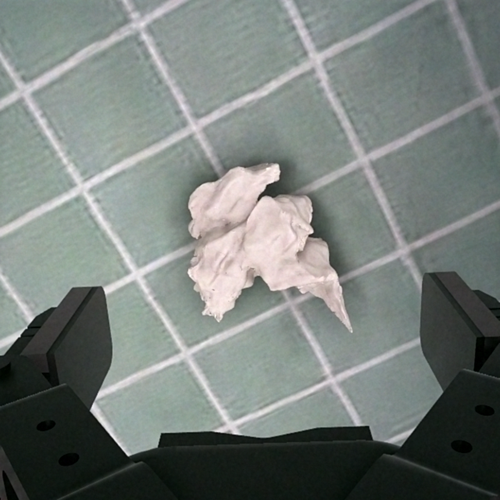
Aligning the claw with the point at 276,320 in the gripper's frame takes 0.6 centimetres to the right and 3.9 centimetres down.
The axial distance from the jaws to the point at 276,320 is 7.4 centimetres.
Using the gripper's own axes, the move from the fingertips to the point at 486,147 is 8.0 centimetres to the right, 3.0 centimetres up and 7.3 centimetres forward.
